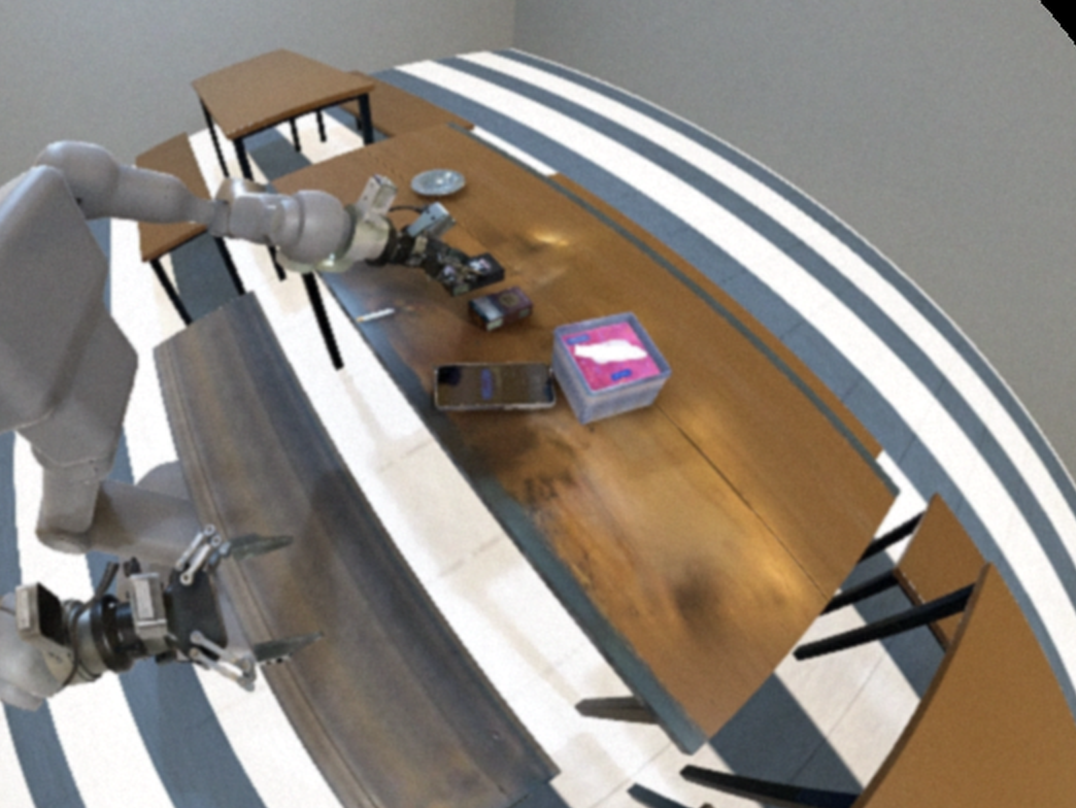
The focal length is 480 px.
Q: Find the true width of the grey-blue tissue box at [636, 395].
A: I'd put it at 0.155 metres.
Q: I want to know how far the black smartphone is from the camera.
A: Roughly 0.701 metres from the viewpoint.
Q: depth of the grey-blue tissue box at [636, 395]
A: 0.668 metres from the camera.
